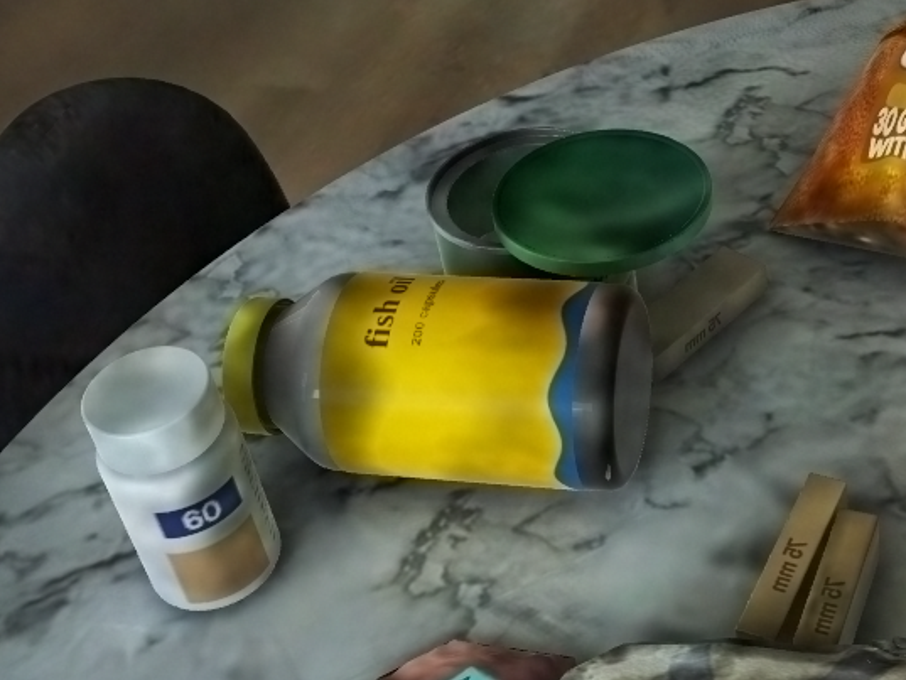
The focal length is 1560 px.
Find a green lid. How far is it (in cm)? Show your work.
Position in the image: (614, 184)
Edge pixels: (494, 224), (711, 180)
Apparent span = √((711 − 494)² + (224 − 180)²) = 221 px
Real span ≈ 9.1 cm
Depth = focal length × real span / apparent span = 1560 × 9.1 / 221 = 64.2 cm
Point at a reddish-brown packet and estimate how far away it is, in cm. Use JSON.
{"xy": [449, 677], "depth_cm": 53.9}
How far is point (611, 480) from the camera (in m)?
0.580
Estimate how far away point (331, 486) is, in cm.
63.3
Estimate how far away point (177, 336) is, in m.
0.718
